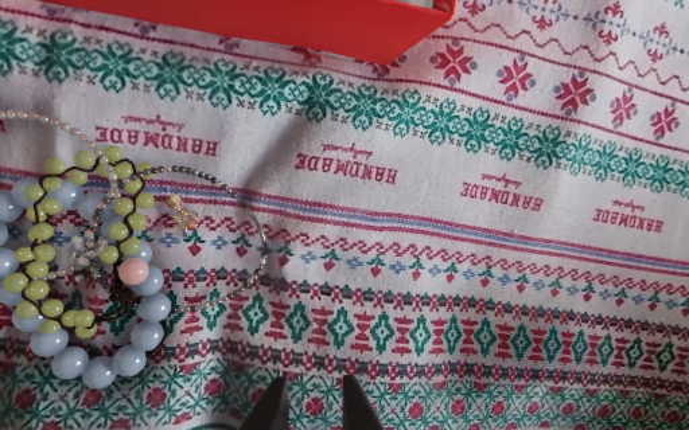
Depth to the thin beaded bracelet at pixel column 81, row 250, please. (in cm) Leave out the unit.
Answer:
14.4
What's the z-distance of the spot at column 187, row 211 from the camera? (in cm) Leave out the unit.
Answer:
16.0
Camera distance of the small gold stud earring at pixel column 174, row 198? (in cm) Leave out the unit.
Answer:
15.3
